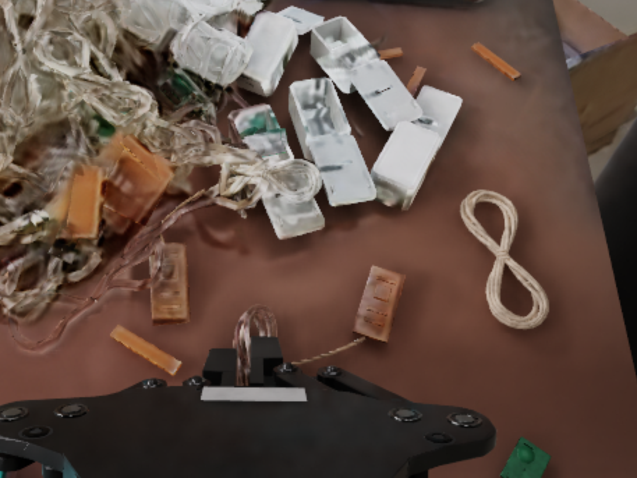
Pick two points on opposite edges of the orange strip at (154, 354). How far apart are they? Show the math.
True size ~ 2.3 cm
Edge pixels: (113, 330), (178, 369)
Size in pixels = sqrt((178 - 113)**2 + (369 - 330)**2) = 76 px
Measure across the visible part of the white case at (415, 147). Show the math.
True size ~ 1.6 cm
Edge pixels: (390, 135), (434, 157)
Size in pixels = sqrt((434 - 390)**2 + (157 - 135)**2) = 49 px
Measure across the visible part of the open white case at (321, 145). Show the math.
True size ~ 1.7 cm
Edge pixels: (303, 153), (349, 134)
Size in pixels = sqrt((349 - 303)**2 + (153 - 134)**2) = 50 px
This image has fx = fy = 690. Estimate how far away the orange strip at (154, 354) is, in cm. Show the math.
Depth = focal length * true size / size in pixels = 690 * 2.3 / 76 = 20.9 cm
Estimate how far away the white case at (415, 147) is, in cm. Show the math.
Depth = focal length * true size / size in pixels = 690 * 1.6 / 49 = 22.5 cm
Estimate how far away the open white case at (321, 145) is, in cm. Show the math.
Depth = focal length * true size / size in pixels = 690 * 1.7 / 50 = 23.5 cm
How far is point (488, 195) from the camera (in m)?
0.23
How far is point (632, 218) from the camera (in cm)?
35.9
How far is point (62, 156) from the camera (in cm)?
21.3
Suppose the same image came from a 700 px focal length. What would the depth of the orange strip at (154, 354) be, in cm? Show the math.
Depth = focal length * true size / size in pixels = 700 * 2.3 / 76 = 21.2 cm
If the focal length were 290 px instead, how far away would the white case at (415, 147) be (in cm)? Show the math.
Depth = focal length * true size / size in pixels = 290 * 1.6 / 49 = 9.5 cm
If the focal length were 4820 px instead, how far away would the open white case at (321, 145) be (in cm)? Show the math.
Depth = focal length * true size / size in pixels = 4820 * 1.7 / 50 = 163.9 cm
